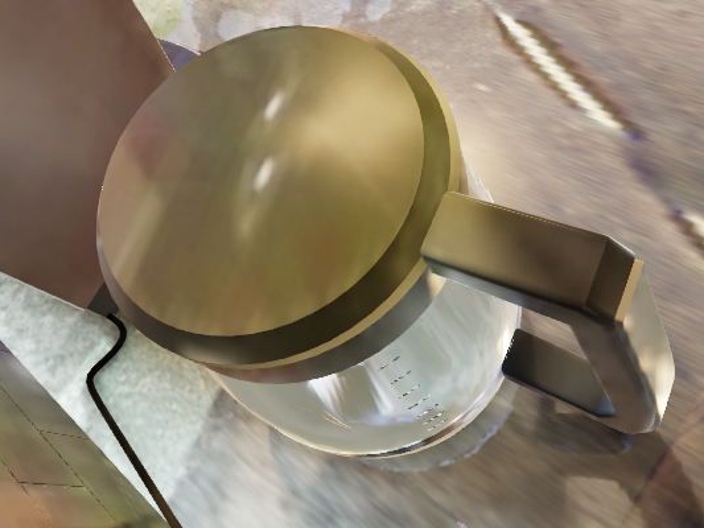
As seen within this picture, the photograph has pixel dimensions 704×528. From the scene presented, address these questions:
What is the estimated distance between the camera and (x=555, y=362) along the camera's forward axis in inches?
11.16

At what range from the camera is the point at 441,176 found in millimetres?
186

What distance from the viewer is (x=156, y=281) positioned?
19.4 cm

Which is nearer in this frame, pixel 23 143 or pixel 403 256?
pixel 403 256

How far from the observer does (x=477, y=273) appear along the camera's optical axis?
0.556 ft

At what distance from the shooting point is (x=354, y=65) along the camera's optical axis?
0.204m

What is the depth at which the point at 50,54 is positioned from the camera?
1.008ft

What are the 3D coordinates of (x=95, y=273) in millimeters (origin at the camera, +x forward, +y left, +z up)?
(389, 165, -6)

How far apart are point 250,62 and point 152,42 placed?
17.1 cm

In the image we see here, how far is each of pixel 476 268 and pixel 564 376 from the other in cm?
13.9

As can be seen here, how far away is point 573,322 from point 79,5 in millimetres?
287

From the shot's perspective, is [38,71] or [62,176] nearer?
[38,71]

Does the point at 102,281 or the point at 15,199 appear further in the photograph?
the point at 102,281

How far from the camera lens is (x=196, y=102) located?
217mm

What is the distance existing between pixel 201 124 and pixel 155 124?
2.0cm

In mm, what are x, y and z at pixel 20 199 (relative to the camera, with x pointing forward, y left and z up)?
(324, 179, 35)

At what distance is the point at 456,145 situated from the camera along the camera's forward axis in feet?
0.628

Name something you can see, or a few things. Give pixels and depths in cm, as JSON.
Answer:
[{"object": "glass container", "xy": [558, 268], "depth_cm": 16.4}]
